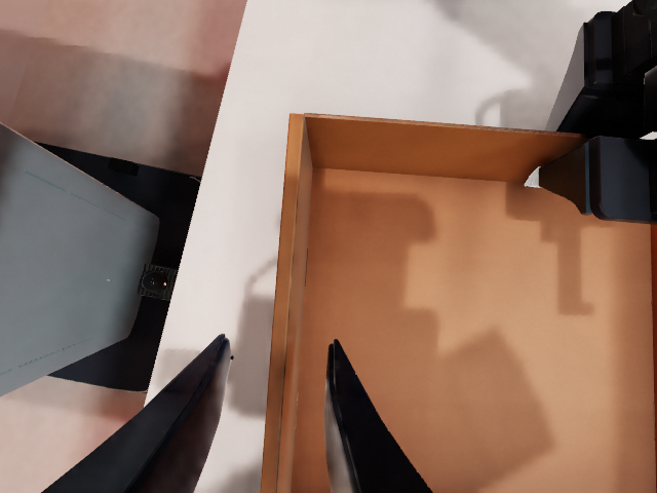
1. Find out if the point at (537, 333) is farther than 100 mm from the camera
yes
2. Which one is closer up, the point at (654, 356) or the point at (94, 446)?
The point at (654, 356) is closest.
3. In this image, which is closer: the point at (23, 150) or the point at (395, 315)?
The point at (395, 315), I think.
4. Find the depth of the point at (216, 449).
That's 181 mm.
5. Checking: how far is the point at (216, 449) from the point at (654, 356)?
Roughly 242 mm in a straight line.
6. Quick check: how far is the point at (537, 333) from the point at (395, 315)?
Around 78 mm.
